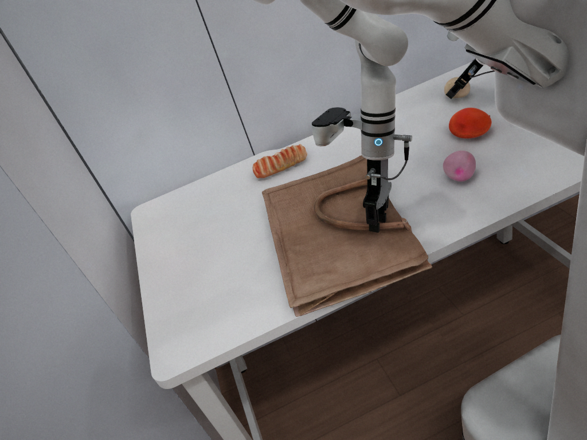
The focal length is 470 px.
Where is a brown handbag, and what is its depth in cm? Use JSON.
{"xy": [338, 246], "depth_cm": 91.0}
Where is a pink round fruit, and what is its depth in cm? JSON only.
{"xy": [458, 162], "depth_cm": 96.3}
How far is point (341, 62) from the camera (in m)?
1.26
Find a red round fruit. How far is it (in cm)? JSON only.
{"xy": [468, 128], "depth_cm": 107.6}
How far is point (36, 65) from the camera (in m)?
1.03
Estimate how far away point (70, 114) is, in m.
1.10
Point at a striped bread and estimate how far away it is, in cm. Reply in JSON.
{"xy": [274, 162], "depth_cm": 119.0}
